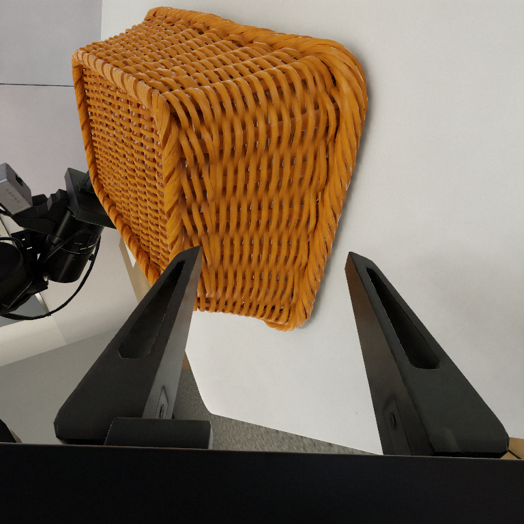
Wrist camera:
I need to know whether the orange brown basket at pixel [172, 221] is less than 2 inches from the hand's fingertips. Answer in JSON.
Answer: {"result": false}
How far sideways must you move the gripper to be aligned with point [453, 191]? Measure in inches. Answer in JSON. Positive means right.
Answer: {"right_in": 3.0}
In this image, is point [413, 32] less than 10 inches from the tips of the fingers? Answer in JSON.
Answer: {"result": true}
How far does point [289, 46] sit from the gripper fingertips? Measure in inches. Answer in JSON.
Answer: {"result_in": 4.9}
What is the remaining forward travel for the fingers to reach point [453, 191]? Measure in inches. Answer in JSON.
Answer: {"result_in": 1.2}
